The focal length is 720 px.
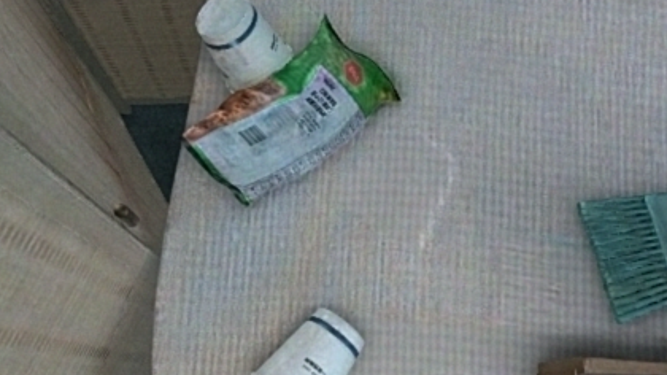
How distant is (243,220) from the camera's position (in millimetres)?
715

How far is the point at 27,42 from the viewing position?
2.154 ft

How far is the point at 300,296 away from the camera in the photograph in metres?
0.696

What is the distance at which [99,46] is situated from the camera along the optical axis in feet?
4.063

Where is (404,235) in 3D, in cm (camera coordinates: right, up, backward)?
(6.6, -4.9, -71.5)

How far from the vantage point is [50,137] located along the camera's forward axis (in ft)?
1.709

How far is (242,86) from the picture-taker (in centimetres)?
71.4

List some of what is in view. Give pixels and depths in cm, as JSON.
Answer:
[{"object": "white paper cup", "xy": [302, 366], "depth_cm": 61.5}, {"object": "snack bag", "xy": [305, 124], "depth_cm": 69.3}]

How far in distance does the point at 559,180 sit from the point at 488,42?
6.34 inches

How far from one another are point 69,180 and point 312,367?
26.2 centimetres

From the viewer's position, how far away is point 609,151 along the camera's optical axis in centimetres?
74.4

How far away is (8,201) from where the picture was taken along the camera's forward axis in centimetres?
42.4

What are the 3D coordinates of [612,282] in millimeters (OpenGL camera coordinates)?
(257, -90, -701)
